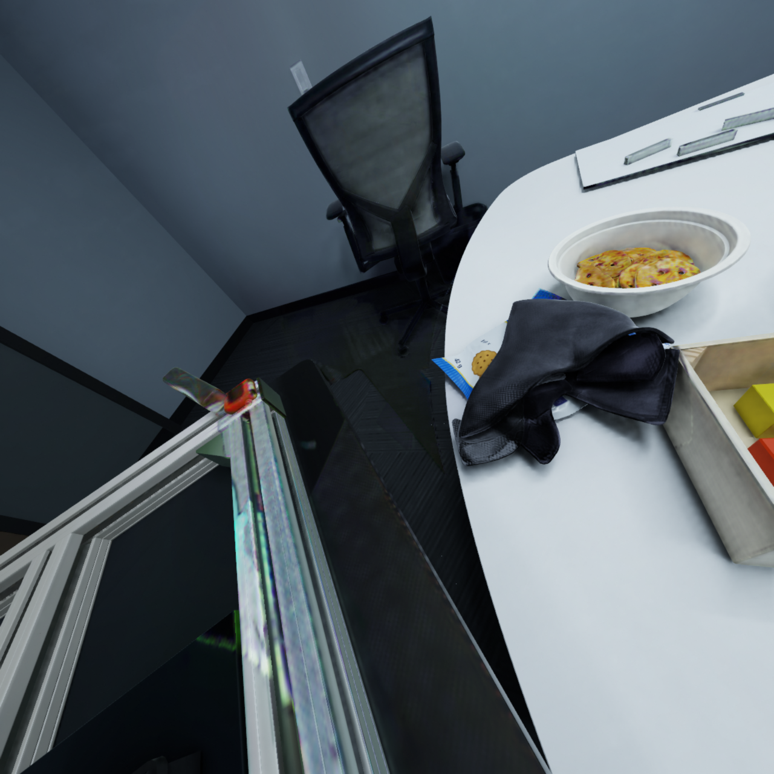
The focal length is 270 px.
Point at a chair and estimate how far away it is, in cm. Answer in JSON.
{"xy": [368, 165], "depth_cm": 113.6}
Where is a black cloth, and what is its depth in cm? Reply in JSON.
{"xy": [545, 339], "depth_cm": 28.1}
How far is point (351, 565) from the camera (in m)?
0.164
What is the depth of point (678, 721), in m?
0.143
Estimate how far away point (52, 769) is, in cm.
12.4
